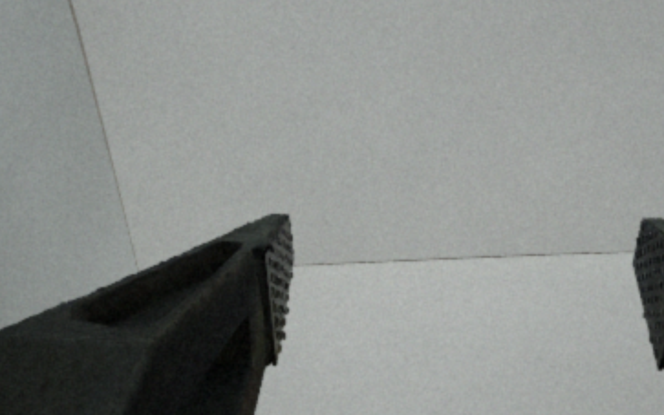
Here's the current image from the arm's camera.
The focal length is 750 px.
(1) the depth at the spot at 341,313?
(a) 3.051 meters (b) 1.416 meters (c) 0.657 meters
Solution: c
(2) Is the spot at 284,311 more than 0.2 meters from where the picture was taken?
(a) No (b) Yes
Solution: a
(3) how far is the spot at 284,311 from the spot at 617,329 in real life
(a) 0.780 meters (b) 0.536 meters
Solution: b
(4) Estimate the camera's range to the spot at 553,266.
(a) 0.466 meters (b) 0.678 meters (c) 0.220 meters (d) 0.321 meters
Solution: b
